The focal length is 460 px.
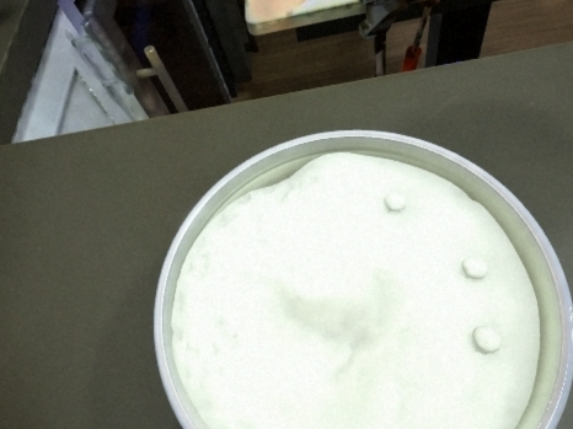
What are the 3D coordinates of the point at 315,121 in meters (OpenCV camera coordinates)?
(0.020, -0.067, 0.328)

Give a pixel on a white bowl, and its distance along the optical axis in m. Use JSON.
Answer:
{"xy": [433, 156], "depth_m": 0.220}

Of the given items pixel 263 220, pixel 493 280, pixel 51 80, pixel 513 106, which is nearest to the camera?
pixel 493 280

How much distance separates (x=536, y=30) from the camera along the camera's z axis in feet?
5.047

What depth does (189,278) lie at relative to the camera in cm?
21.7

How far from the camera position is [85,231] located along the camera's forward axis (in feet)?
1.042

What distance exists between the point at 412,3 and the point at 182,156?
1.360 ft

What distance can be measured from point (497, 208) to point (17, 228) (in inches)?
12.43

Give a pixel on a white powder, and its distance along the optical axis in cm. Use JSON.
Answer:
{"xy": [344, 287], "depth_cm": 21.8}

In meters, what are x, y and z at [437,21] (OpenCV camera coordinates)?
(0.223, -0.288, 0.694)

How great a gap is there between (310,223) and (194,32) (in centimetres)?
110.9

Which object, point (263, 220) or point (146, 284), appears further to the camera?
point (146, 284)

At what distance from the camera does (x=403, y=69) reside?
0.713 metres

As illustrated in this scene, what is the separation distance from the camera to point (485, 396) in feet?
0.593

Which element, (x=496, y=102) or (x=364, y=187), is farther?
(x=496, y=102)

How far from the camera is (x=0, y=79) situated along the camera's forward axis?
16.94 inches

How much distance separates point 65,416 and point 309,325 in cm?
15.2

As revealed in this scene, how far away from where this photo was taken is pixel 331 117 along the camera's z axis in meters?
0.327

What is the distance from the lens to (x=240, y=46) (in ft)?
4.744
